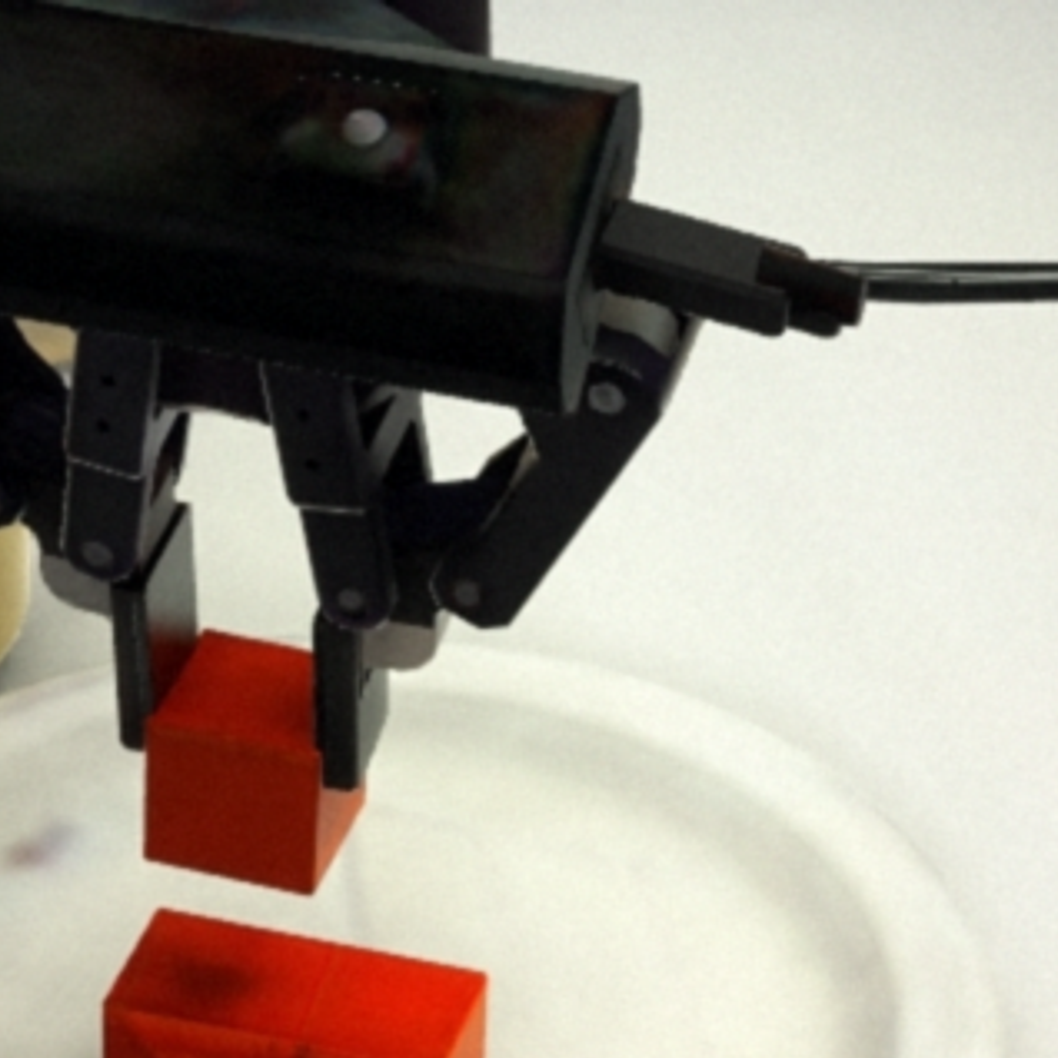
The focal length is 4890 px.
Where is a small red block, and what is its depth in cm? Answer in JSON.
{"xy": [264, 773], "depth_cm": 76.7}
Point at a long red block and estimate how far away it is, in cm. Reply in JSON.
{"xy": [334, 1053], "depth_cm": 79.7}
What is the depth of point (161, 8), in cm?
60.2
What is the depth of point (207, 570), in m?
0.971
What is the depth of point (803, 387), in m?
1.035
